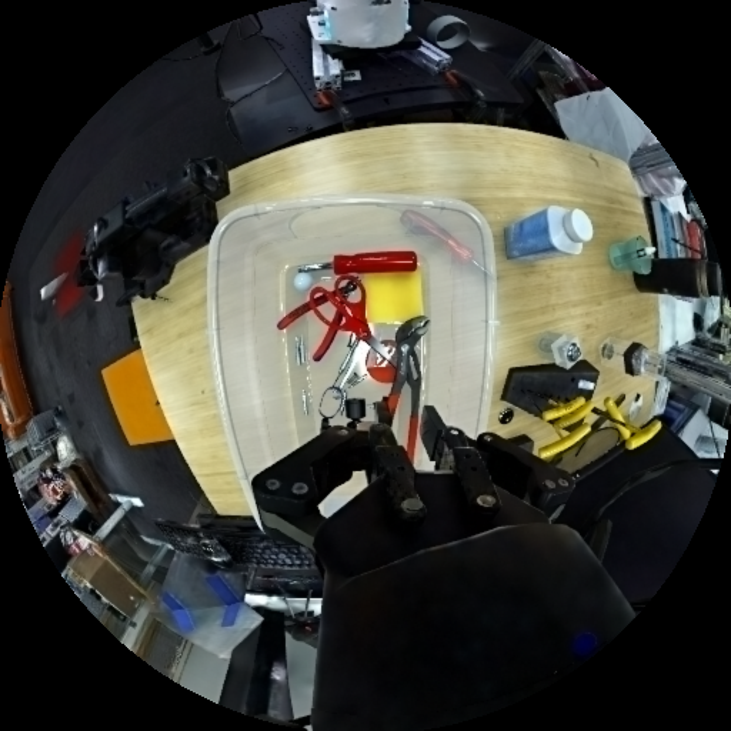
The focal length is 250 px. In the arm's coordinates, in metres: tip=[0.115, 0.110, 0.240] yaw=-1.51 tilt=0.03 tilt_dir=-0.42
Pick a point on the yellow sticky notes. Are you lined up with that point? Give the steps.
Yellow sticky notes: at (390, 306)
Going straight down, the gripper lands at: (382, 359)
Offset right in the picture ≈ 0.004 m
Offset up in the picture ≈ 0.073 m
Picture right, in the arm's axes = (cos(yaw), sin(yaw)) = (cos(-1.51), sin(-1.51)) = (0.061, -0.998)
Picture up, in the arm's axes = (-sin(yaw), cos(yaw)) = (0.998, 0.061)
Move = offset right · picture right + offset up · picture up = 0.004 · (0.061, -0.998) + 0.073 · (0.998, 0.061) = (0.073, 0.000) m
Goal = tip + move = (0.115, 0.110) + (0.073, 0.000) = (0.188, 0.110) m
Length of the move = √(0.073² + 0.000²) = 0.073 m
Lined up (within 0.02 m)? 0.073 ≥ 0.02, so no
